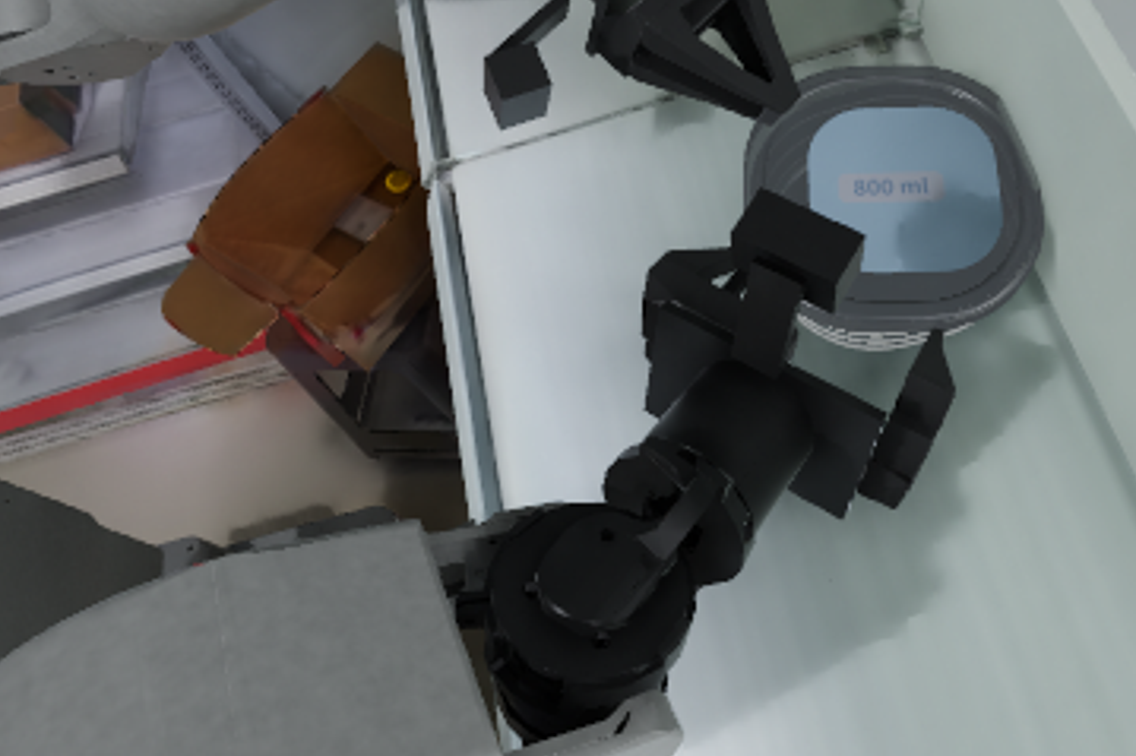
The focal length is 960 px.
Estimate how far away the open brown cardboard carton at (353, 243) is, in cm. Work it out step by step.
Actual span ≈ 34.3 cm
Endpoints: (247, 158), (423, 300)
Span in the image = √((423 - 247)² + (300 - 158)²) = 226 px
Distance = focal length · actual span / span in the image = 960 · 34.3 / 226 = 145.7 cm
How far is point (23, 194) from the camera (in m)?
1.446
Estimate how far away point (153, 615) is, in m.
0.261
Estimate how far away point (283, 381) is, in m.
2.093
